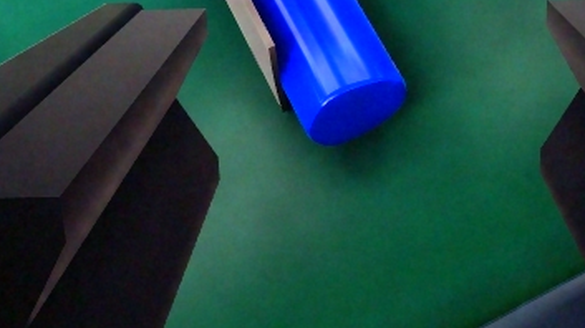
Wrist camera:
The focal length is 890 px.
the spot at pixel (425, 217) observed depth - 16.1 cm.
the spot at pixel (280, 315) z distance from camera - 15.6 cm.
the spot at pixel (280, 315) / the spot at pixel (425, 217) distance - 3.1 cm.
